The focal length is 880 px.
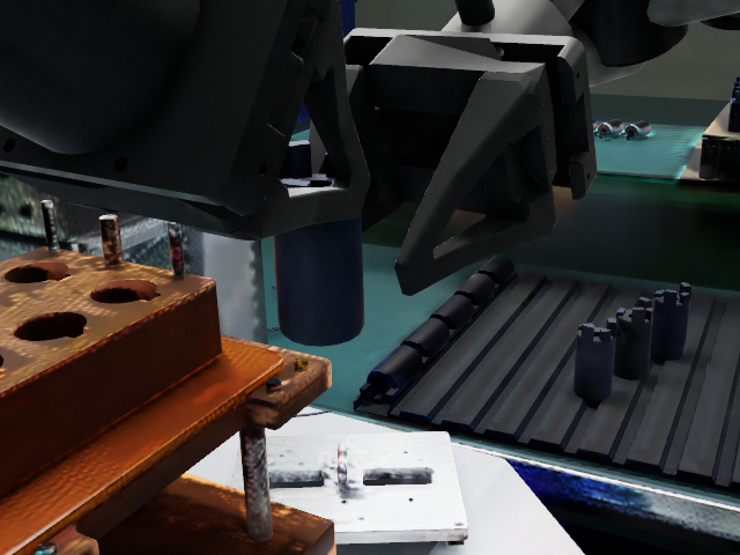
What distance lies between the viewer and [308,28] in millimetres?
209

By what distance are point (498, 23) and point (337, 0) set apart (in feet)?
0.469

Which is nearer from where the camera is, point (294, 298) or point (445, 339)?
point (294, 298)

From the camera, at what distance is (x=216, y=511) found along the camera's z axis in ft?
1.523

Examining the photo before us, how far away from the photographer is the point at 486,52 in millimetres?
323

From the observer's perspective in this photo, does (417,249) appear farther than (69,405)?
No

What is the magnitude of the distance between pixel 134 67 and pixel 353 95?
0.157 meters

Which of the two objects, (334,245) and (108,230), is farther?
(108,230)

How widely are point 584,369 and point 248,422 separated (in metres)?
0.363

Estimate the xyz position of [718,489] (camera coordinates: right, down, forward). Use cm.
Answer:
(23.3, 14.2, 58.8)

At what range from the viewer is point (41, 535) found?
0.965 ft

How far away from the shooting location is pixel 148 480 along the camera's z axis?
0.339 m

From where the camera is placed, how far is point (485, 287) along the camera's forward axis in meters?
0.881

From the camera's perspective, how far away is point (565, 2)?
0.365 meters

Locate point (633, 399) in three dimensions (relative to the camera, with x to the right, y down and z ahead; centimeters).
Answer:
(20.7, 9.6, 69.1)

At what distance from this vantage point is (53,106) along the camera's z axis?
17.8 centimetres

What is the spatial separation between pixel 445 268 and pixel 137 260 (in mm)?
402

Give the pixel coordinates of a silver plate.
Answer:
(338, 502)

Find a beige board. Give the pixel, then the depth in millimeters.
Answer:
(723, 118), 1433 millimeters
